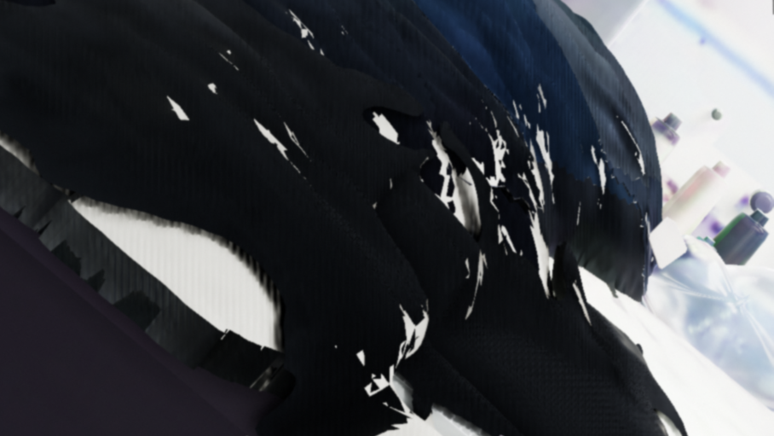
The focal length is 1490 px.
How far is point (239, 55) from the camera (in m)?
0.65
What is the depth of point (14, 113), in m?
0.54
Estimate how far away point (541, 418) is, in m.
0.66
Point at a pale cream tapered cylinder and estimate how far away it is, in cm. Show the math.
Pixel: (692, 208)
Endpoints: (684, 183), (713, 207)
Size in the image = sqrt((713 - 684)^2 + (207 - 183)^2) = 38 px
Actual size: about 3.3 cm
Distance = focal length * actual size / size in the image = 1490 * 3.3 / 38 = 129.4 cm
